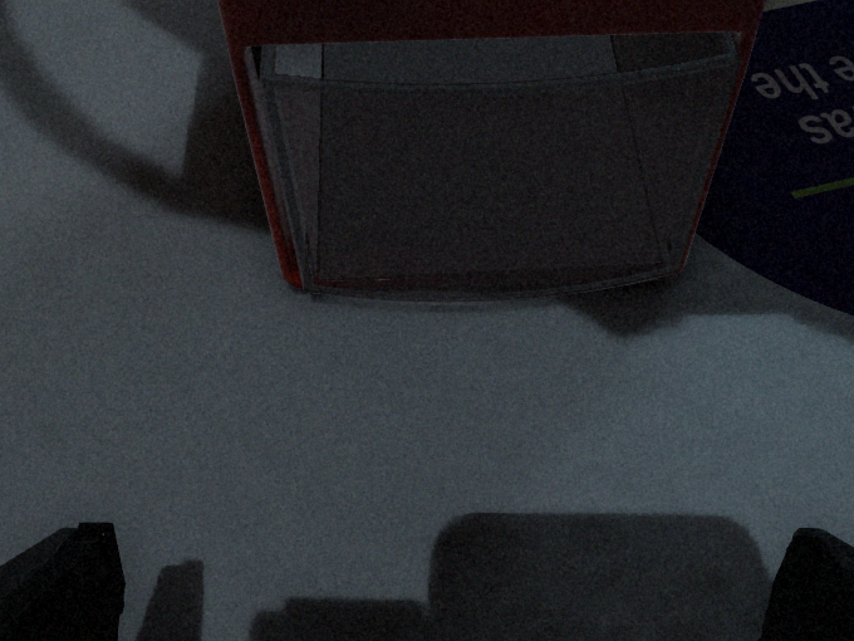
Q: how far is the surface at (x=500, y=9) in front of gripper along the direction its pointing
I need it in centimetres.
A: 4.2
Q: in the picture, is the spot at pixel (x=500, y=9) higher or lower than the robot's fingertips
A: Higher
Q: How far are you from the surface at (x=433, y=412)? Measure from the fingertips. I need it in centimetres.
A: 4.3
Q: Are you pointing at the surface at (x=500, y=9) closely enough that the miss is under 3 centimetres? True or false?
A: False
